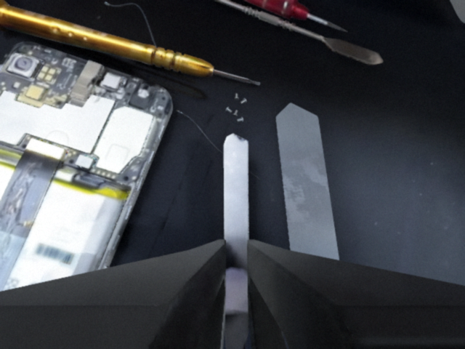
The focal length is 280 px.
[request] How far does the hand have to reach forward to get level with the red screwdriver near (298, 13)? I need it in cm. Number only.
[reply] 6.0
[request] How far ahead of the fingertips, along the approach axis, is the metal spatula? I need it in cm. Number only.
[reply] 5.9
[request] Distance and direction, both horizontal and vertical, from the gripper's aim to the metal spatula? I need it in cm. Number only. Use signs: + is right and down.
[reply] [6.8, -7.6]
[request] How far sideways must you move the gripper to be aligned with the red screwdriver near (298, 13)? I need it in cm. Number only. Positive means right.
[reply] 3.1
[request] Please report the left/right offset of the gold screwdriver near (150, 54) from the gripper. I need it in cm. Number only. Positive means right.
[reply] -3.7
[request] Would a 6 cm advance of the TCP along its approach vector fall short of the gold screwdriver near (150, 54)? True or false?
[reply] false
